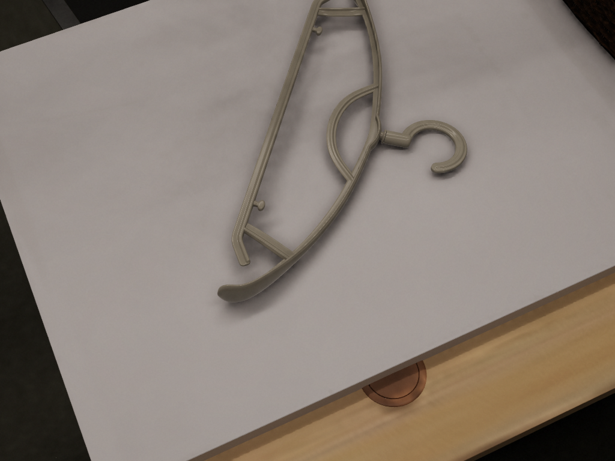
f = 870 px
Which has more distance from the camera: pixel column 172, row 65 or pixel column 396, row 272? Reply in plain English. Comparing how far pixel column 396, row 272 and pixel column 172, row 65 are from the camera, the farther is pixel column 172, row 65.
How far into the scene is the plastic clothes hanger seen at column 281, row 268, counting from the camera? Reply in plain English. Along the camera's viewing axis, the plastic clothes hanger seen at column 281, row 268 is 75.4 centimetres out.
The plastic clothes hanger seen at column 281, row 268 to pixel column 570, row 216, how far? Reply in plain English. The distance of the plastic clothes hanger seen at column 281, row 268 from pixel column 570, row 216 is about 27.0 centimetres.
How far from the camera would you say pixel column 68, row 169 is? Reply in plain English. Along the camera's viewing axis, pixel column 68, row 169 is 84.3 centimetres out.
Would you say pixel column 197, row 419 or pixel column 131, row 17 is farther from the camera? Reply in plain English. Of pixel column 197, row 419 and pixel column 131, row 17, the camera is farther from pixel column 131, row 17.
does pixel column 376, row 176 sit further than 180 centimetres away from the lens no
What is the distance between the camera and pixel column 570, row 216? Reply in plain English. The range from the camera to pixel column 570, row 216 is 79.6 centimetres.
Checking: how far is pixel column 376, row 176 from pixel column 197, row 419? Reply in plain English. The vector from pixel column 376, row 176 to pixel column 197, row 419 has a length of 28.2 centimetres.
